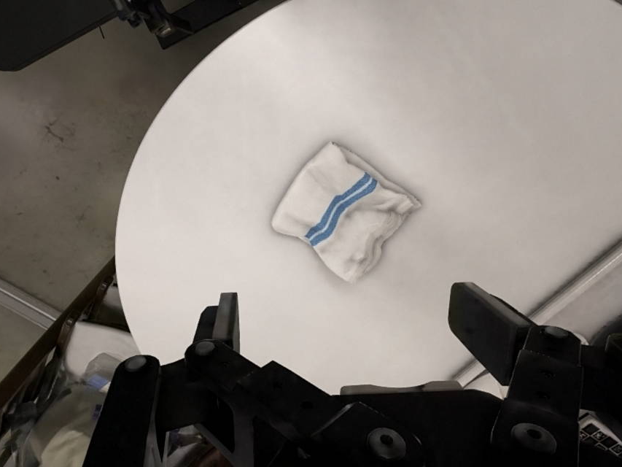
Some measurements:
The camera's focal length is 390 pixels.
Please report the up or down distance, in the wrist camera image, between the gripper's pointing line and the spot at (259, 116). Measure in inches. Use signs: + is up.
2.9
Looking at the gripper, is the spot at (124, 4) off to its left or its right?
left
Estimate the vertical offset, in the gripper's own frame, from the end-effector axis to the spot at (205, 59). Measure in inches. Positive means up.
5.7
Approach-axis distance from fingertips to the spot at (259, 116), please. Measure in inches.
15.5
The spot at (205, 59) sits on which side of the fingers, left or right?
left
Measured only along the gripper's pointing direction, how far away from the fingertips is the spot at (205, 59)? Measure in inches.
15.5
